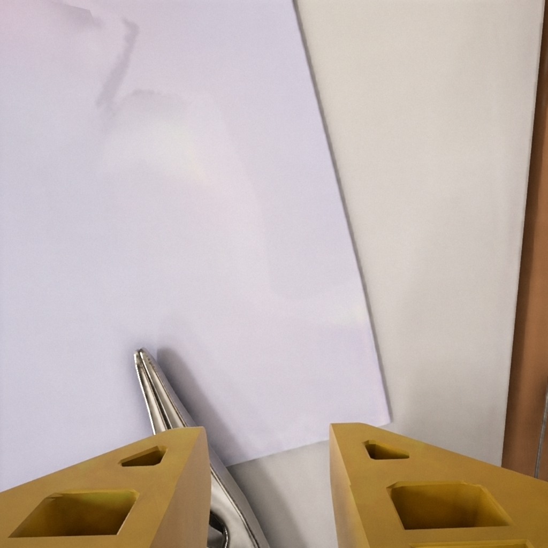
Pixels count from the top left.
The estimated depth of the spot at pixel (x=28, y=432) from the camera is 5.8in.
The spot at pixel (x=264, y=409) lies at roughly 5.8in from the camera.
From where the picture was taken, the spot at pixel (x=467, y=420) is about 5.9in away.
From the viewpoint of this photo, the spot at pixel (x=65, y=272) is 5.5in away.
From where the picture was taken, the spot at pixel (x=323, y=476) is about 6.0in away.
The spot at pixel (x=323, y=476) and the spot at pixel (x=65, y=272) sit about 3.1in from each other.
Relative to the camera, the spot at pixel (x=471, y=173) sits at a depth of 5.4in.
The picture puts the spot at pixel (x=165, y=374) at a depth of 5.7in.
